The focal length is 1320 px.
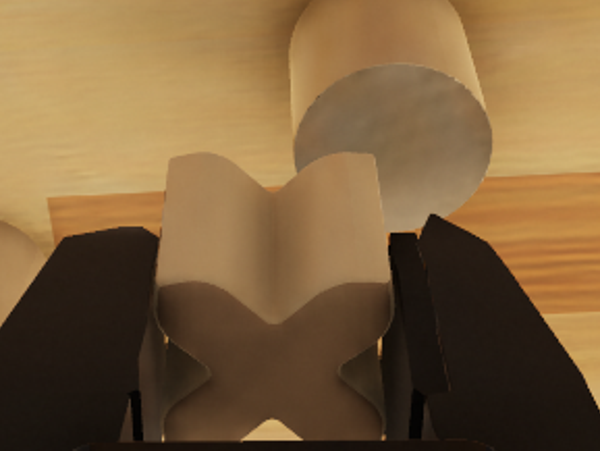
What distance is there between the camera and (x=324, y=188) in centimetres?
14.9

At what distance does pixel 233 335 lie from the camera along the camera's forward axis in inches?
5.40

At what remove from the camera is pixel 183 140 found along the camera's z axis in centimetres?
22.2

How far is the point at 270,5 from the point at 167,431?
3.41 inches

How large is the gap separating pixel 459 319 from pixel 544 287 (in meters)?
0.118

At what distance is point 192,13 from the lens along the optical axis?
209 millimetres

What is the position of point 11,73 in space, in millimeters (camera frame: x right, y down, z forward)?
(-47, -25, 214)

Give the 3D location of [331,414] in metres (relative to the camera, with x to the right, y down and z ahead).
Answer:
(0.003, 0.020, 0.143)

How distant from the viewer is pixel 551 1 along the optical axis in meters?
0.210

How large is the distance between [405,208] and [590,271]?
6.0 centimetres

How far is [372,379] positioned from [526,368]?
28mm

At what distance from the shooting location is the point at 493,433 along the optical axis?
114mm

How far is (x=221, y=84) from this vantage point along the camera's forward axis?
0.710 ft

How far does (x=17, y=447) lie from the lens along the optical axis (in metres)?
0.110
